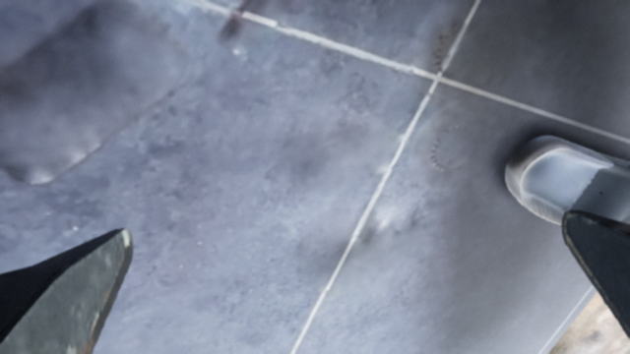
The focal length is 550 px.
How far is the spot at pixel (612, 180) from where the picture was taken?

0.635 metres

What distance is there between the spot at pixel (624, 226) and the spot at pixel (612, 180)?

0.598 metres

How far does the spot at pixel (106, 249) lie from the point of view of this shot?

0.112 metres

